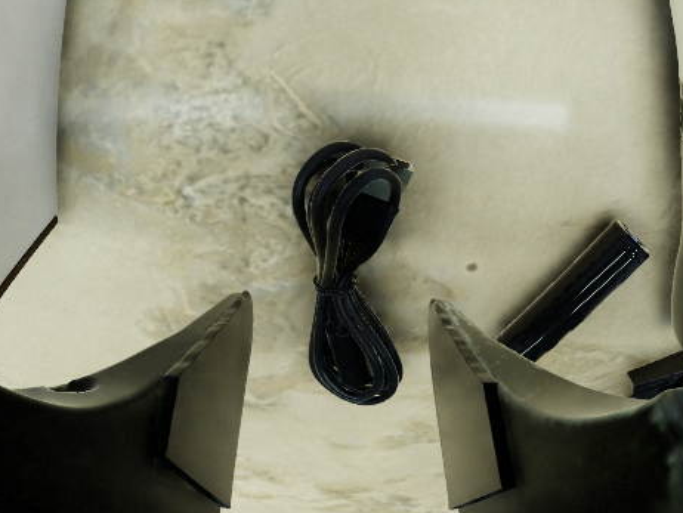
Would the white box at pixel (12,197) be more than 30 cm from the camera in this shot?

nope

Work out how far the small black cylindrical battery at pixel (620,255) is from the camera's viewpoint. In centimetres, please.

15.3

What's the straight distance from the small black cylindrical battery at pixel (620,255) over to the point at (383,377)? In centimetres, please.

9.4

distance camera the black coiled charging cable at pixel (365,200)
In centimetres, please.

14.5

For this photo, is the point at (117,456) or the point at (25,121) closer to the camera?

point at (117,456)

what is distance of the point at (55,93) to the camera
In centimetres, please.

13.9

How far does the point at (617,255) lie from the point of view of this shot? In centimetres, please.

15.4

